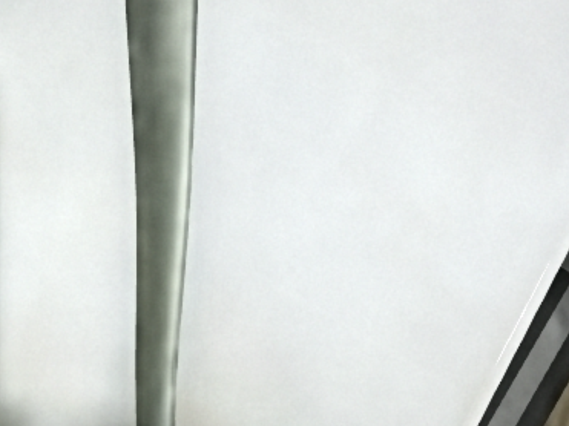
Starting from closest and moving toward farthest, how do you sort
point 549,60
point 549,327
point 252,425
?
point 252,425 → point 549,60 → point 549,327

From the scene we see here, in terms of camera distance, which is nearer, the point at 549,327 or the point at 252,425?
the point at 252,425

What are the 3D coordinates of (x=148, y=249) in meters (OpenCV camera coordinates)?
(-0.021, 0.005, 0.114)

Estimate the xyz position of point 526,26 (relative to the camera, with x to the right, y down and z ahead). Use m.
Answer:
(0.056, -0.043, 0.189)

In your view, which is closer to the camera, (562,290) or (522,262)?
(522,262)

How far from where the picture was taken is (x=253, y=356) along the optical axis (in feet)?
0.548

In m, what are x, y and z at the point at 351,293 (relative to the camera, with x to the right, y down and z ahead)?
(0.015, 0.018, 0.172)

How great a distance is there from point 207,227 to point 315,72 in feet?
0.145

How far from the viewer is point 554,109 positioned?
0.186m

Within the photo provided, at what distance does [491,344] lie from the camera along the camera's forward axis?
17.3 centimetres

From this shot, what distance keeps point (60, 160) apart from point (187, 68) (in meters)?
0.066

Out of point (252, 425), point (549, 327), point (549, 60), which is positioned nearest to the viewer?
point (252, 425)

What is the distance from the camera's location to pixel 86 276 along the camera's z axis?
6.54 inches

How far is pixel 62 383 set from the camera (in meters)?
0.161

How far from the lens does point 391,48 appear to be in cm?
18.5

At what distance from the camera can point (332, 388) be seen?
0.168m

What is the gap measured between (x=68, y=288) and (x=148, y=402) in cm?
6.1

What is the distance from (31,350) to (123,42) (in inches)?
2.91

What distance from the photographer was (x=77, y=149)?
0.172 meters

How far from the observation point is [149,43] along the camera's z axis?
116mm

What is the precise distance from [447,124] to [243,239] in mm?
54

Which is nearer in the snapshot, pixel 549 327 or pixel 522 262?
pixel 522 262

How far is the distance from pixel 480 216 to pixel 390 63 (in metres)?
0.041
